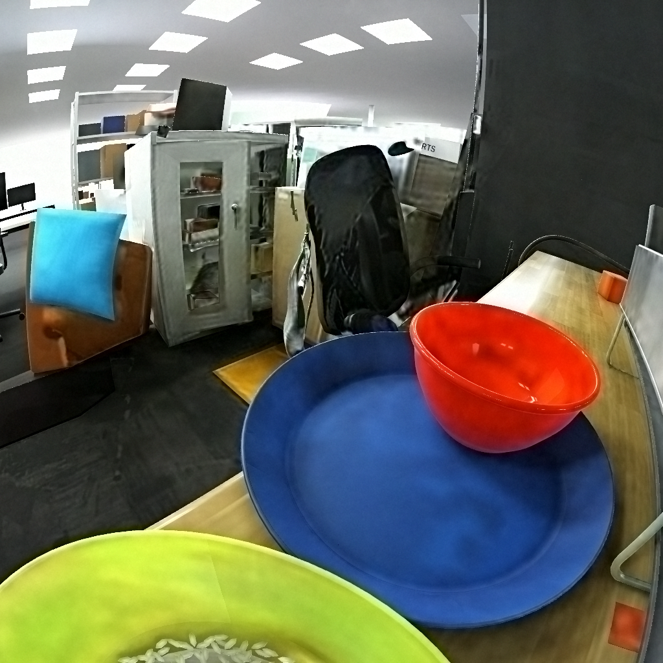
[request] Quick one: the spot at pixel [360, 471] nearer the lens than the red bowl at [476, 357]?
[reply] Yes
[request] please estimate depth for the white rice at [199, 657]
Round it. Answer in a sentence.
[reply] Relative to the camera, the white rice at [199, 657] sits at a depth of 6 cm.
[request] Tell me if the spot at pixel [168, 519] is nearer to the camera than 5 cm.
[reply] No
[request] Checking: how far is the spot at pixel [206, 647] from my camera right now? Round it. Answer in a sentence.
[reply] The z-distance from the camera to the spot at pixel [206, 647] is 6 cm.
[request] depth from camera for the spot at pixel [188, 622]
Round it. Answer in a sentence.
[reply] The depth at the spot at pixel [188, 622] is 7 cm.
